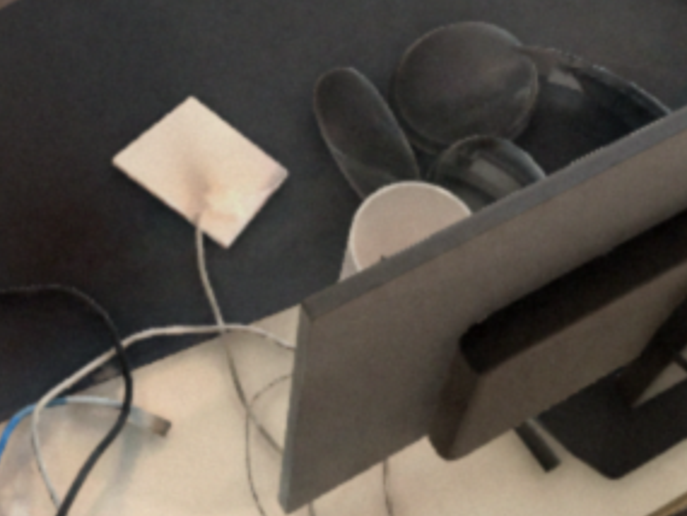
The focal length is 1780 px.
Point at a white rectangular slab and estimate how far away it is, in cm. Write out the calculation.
Pixel: (210, 155)
Endpoints: (149, 128), (257, 211)
Size in the image = √((257 - 149)² + (211 - 128)²) = 136 px
Actual size ≈ 8.8 cm
Depth = focal length × actual size / size in the image = 1780 × 8.8 / 136 = 115.2 cm
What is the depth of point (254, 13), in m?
1.194
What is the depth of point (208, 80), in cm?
116.5
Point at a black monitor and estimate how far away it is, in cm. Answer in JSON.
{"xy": [582, 346], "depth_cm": 94.3}
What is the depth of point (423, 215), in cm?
104.5
